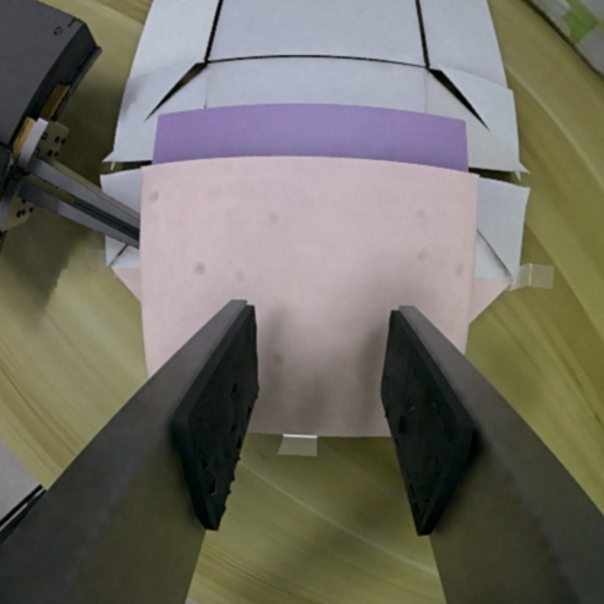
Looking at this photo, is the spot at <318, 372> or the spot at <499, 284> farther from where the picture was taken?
The spot at <499, 284>
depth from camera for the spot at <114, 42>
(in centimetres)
16 centimeters
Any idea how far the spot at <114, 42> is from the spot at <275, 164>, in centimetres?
20 centimeters
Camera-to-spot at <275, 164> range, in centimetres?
10 centimeters
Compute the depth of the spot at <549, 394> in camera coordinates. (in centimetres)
18 centimeters
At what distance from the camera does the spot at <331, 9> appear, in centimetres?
15 centimeters
